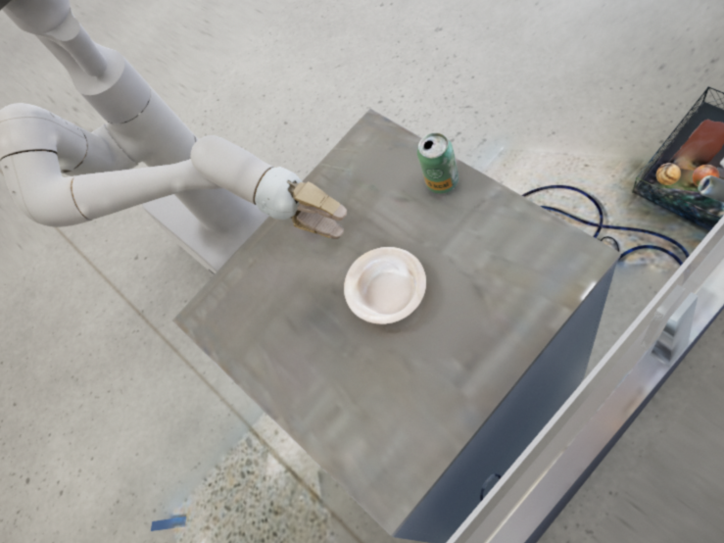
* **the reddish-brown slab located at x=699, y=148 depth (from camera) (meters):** 1.977
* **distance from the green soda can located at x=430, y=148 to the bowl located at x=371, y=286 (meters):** 0.277
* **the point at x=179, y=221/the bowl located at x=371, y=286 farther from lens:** point at x=179, y=221
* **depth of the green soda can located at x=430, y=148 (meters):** 1.103
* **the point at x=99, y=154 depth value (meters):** 1.453
